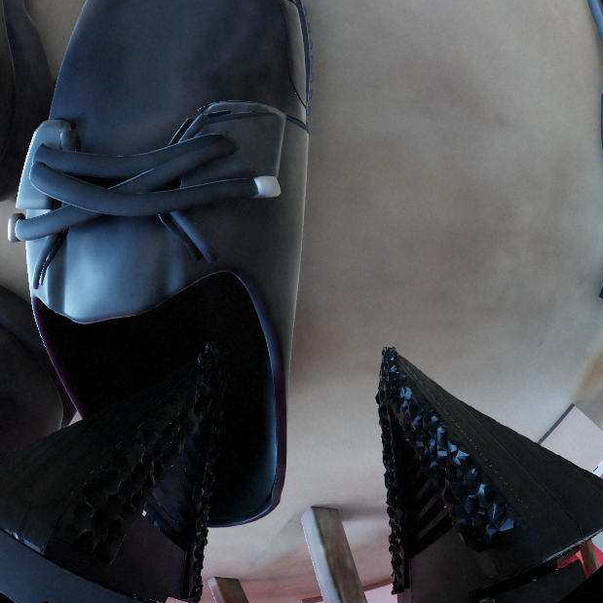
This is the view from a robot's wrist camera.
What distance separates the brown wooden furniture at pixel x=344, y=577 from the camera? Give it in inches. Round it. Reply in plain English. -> It's roughly 8 inches from the lens.
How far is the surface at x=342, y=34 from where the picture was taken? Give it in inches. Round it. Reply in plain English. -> Depth: 4 inches.
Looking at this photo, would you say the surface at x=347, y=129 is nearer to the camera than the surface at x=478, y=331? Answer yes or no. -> yes
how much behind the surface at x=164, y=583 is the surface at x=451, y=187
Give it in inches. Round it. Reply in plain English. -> I'd say 4 inches.
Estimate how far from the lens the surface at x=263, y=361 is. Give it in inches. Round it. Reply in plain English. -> Around 5 inches.
